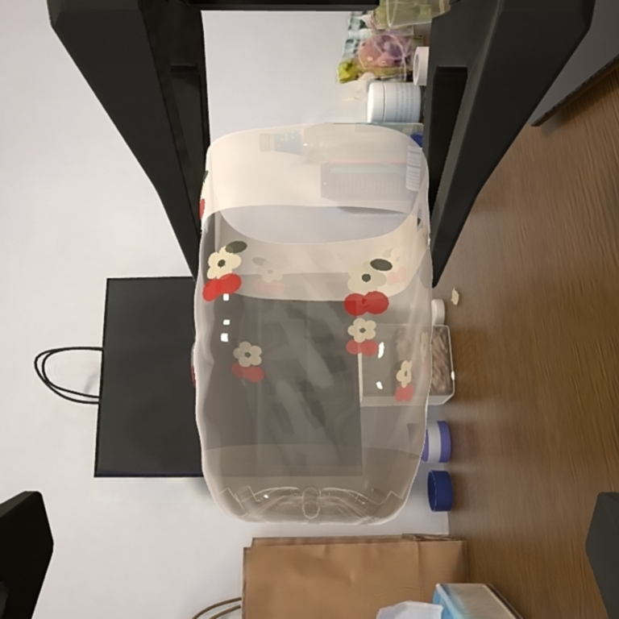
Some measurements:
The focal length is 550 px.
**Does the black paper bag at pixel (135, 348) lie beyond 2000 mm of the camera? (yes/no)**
no

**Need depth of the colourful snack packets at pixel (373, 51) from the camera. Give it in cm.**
89 cm

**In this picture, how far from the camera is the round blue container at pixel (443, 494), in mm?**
711 mm

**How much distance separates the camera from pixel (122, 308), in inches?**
28 in

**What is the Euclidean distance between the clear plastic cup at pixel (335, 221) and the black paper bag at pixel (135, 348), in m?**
0.61 m

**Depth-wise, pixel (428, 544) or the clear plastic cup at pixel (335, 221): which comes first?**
the clear plastic cup at pixel (335, 221)

